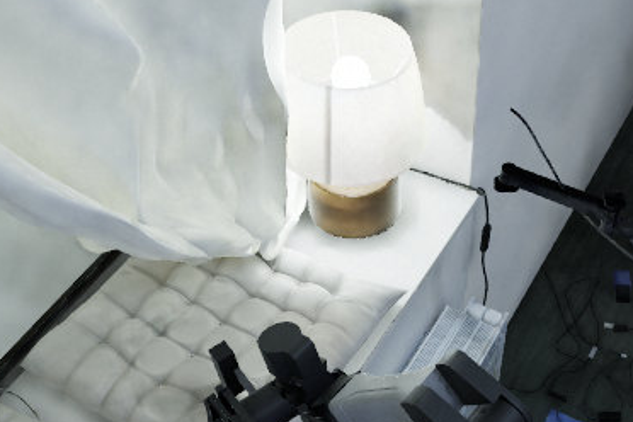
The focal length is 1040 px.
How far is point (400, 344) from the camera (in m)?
1.837
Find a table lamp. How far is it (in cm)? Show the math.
Position in the image: (359, 169)
Edges: (354, 10), (359, 237)
Size in the image = √((359 - 354)² + (237 - 10)²) = 227 px
Physical size ≈ 38.3 cm
Depth = focal length · physical size / size in the image = 1040 · 38.3 / 227 = 175.5 cm
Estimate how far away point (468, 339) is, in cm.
192.6
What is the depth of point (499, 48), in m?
1.738
